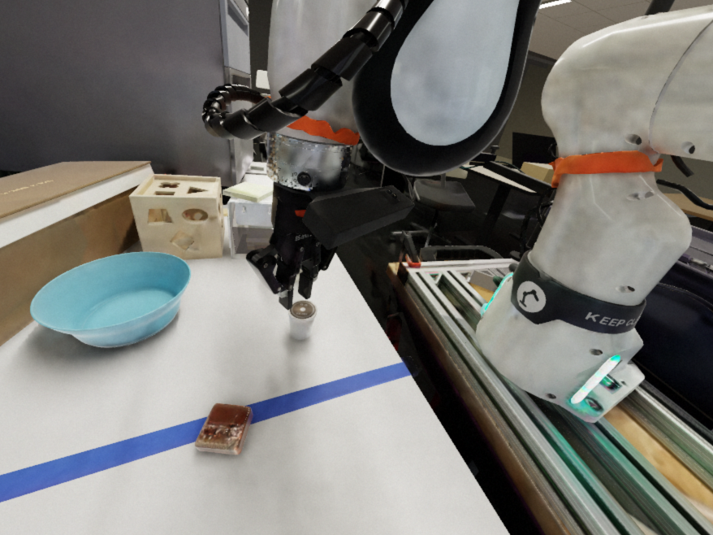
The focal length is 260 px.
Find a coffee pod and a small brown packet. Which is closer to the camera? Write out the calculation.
Coffee pod: pixel (300, 314), depth ≈ 40.8 cm
Small brown packet: pixel (217, 437), depth ≈ 27.9 cm
Compare the depths: 27.9 < 40.8
Closer: small brown packet
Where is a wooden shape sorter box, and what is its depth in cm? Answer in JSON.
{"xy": [163, 213], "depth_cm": 62.1}
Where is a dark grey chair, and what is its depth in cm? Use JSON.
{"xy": [436, 197], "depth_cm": 211.1}
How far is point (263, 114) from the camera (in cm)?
10.3
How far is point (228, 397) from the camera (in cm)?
32.9
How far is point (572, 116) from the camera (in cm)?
26.4
